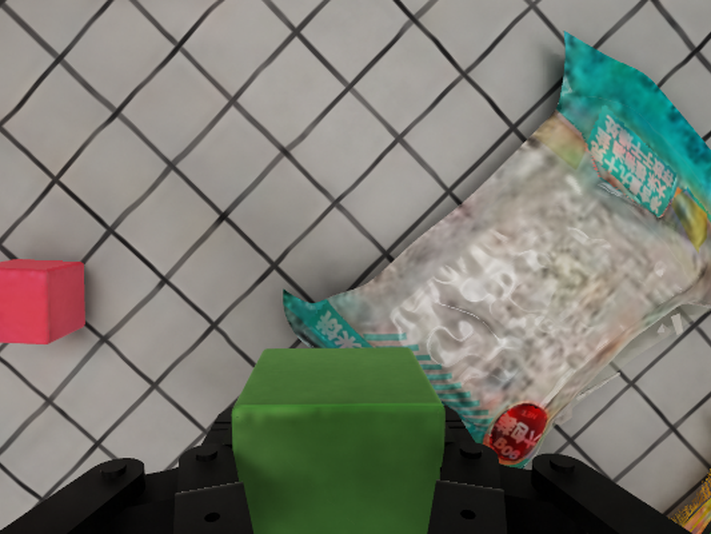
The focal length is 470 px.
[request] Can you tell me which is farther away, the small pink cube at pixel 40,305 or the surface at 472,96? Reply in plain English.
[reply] The surface at 472,96.
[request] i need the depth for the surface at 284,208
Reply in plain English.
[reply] 25.1cm, roughly.
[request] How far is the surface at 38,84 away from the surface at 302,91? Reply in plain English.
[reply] Estimated: 13.5cm.
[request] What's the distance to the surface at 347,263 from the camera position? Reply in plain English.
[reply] Its depth is about 25.7cm.
